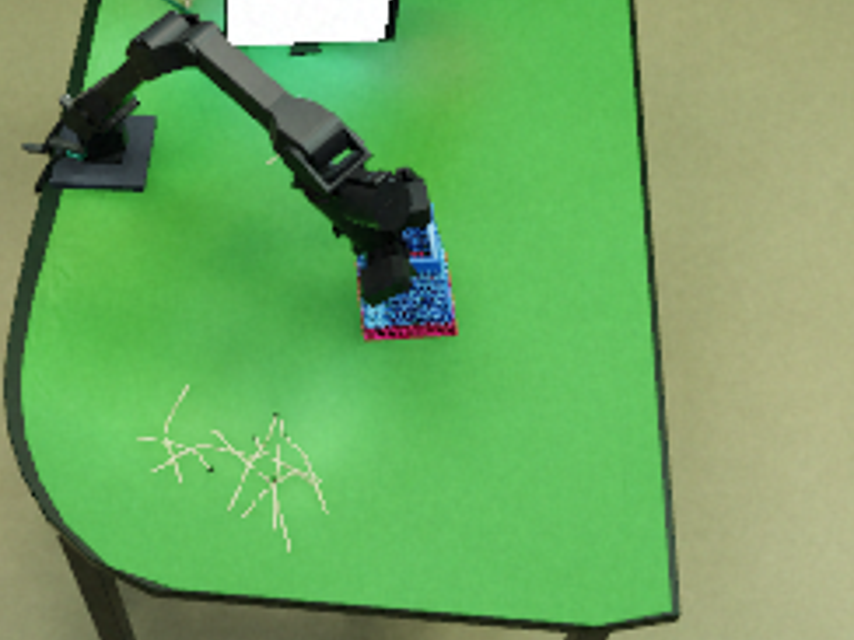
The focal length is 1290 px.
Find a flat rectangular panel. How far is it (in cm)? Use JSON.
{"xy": [330, 1], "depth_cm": 196.2}
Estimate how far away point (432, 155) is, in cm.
191.1
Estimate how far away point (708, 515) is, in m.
2.409
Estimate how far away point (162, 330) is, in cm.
177.7
